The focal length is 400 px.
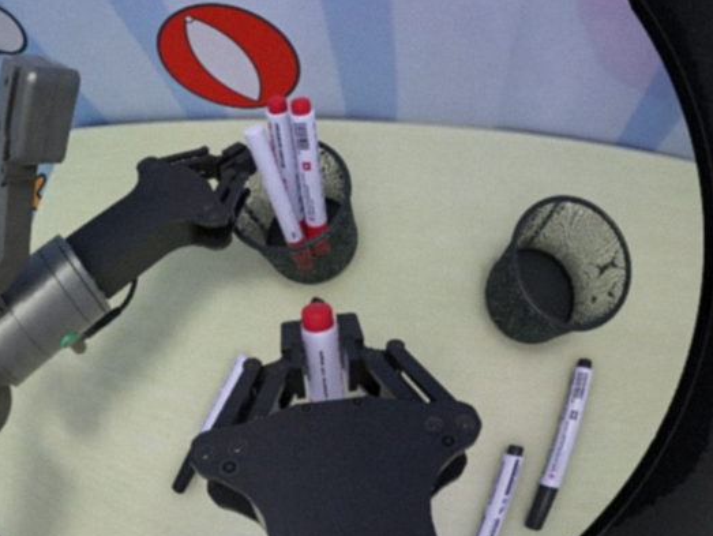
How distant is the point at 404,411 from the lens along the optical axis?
0.122 m

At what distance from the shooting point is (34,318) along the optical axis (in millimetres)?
161

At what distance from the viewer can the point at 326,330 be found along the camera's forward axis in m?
0.164

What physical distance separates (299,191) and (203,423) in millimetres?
212

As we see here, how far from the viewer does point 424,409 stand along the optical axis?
0.402 feet

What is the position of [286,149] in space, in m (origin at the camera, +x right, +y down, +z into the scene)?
(-0.048, -0.083, 0.268)

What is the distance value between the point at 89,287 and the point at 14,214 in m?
0.065

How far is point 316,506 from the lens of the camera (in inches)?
3.70

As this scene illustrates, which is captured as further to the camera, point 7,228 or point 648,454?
point 7,228

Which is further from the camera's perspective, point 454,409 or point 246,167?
point 246,167

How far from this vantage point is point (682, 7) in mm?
11

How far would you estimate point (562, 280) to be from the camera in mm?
332

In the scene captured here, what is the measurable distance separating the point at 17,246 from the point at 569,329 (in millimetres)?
301

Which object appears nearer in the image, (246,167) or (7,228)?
(7,228)

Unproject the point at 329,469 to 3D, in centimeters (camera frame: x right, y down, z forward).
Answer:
(-0.6, 5.7, 10.4)

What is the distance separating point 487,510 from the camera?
0.272m

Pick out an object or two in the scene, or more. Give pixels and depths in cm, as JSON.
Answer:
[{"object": "black mesh pen holder", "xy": [539, 281], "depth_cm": 33.4}, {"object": "white marker", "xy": [273, 172], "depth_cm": 27.0}]
